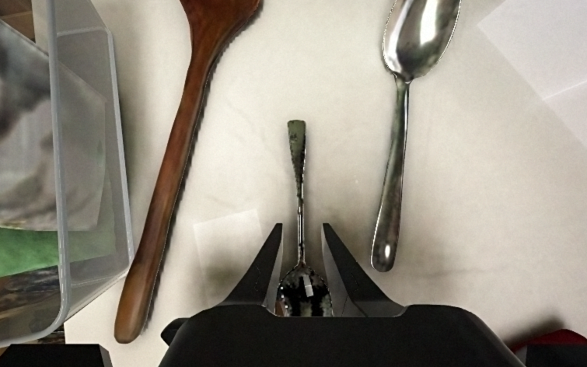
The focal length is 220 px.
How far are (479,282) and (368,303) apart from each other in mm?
143

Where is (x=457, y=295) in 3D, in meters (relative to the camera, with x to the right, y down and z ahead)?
(0.123, 0.085, 0.167)

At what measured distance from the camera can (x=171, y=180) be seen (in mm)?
161

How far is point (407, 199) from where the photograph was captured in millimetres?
177

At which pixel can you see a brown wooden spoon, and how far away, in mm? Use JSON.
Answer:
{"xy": [212, 19], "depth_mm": 191}

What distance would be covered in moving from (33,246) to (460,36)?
35.1 centimetres

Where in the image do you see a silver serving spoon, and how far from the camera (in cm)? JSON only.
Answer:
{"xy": [423, 39], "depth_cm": 18.9}

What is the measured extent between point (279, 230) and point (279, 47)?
0.160 m

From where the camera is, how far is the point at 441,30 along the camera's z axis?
181 millimetres

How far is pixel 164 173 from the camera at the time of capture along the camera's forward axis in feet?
0.526

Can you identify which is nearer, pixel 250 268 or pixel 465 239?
pixel 250 268

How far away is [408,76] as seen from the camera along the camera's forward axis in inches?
7.47

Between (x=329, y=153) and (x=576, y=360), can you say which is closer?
(x=576, y=360)

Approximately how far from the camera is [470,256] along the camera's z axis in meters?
0.172

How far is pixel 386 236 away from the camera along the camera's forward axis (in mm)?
167

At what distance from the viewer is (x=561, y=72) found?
20.1 centimetres

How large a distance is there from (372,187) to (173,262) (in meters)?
0.162

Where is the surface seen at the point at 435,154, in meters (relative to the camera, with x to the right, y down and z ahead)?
(0.118, -0.024, 0.184)

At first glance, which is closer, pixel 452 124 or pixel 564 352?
pixel 564 352
